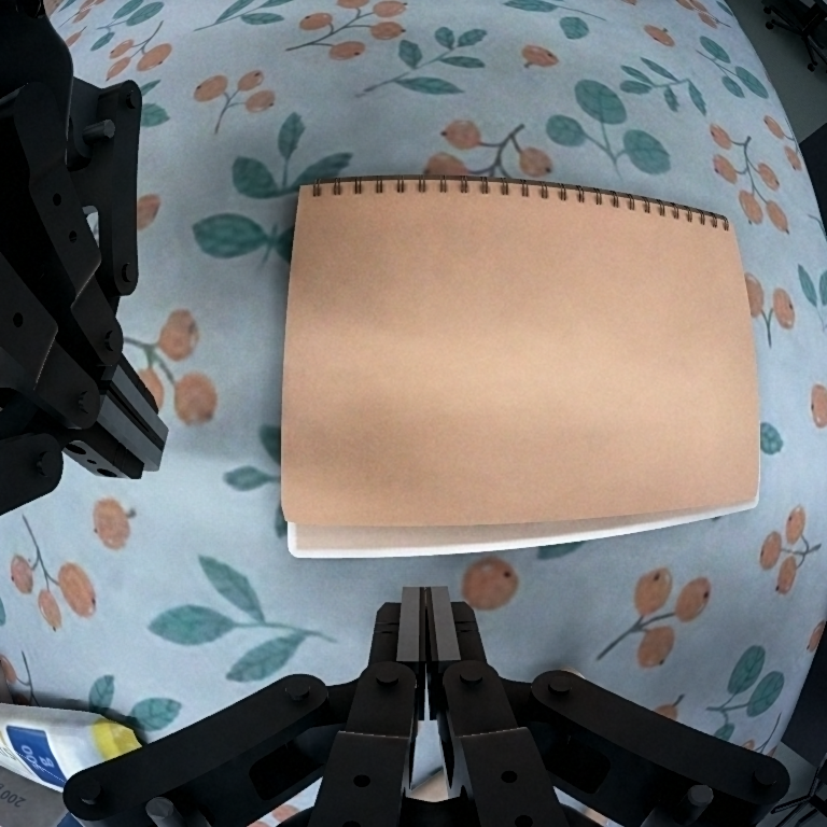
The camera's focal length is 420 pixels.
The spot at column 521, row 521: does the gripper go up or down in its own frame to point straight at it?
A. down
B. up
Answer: B
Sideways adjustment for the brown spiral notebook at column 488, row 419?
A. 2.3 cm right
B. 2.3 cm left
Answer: A
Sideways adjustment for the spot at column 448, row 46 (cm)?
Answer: 1.6 cm right
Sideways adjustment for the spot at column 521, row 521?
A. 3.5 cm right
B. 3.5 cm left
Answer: A
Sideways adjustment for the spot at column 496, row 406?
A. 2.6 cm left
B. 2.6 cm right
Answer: B
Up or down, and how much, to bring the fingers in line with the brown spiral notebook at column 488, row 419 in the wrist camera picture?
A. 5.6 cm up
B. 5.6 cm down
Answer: A
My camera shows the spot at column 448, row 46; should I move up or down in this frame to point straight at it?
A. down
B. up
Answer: B
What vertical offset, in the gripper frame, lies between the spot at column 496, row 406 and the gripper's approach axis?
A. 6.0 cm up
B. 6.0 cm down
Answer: A
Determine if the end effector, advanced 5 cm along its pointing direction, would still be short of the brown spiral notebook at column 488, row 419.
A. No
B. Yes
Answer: A
